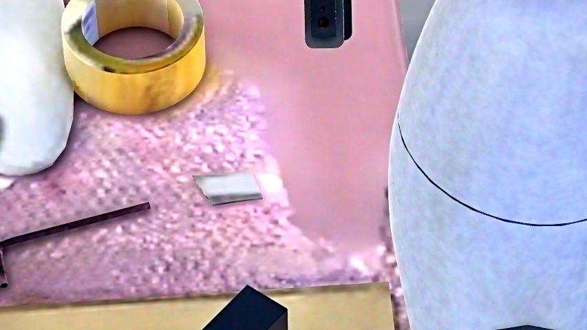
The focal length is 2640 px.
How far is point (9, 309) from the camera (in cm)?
183.8
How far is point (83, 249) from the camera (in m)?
1.882
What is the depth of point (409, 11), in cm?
301.1
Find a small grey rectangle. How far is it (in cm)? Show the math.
Pixel: (241, 185)
Endpoints: (201, 190), (258, 187)
Size in pixels = sqrt((258 - 201)^2 + (190 - 187)^2) = 57 px
Real size: about 4.1 cm
Distance = focal length * real size / size in pixels = 2640 * 4.1 / 57 = 189.9 cm
